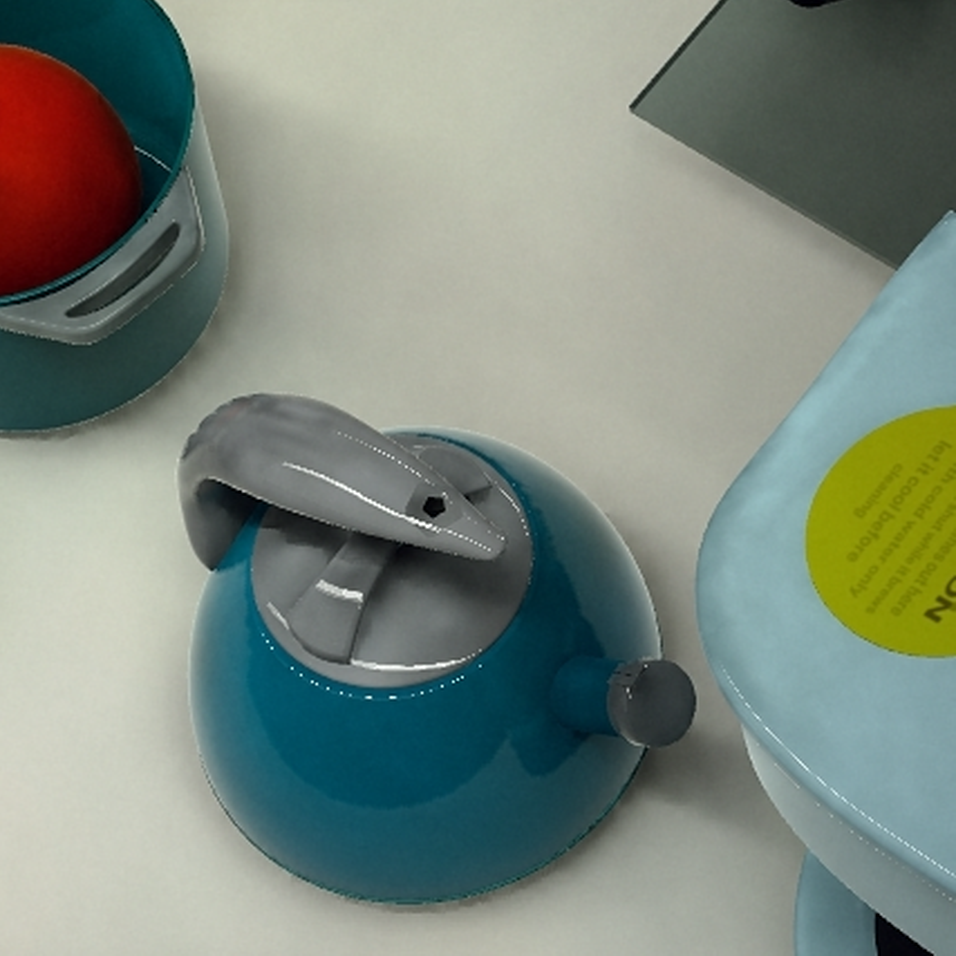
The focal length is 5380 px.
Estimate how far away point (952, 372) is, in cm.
120.9
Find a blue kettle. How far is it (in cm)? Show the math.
Pixel: (542, 780)
Endpoints: (188, 657), (660, 629)
Size in the image = sqrt((660 - 188)^2 + (657 - 629)^2) = 473 px
True size: about 12.3 cm
Depth = focal length * true size / size in the image = 5380 * 12.3 / 473 = 139.9 cm
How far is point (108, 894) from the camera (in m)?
1.421
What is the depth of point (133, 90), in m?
1.514
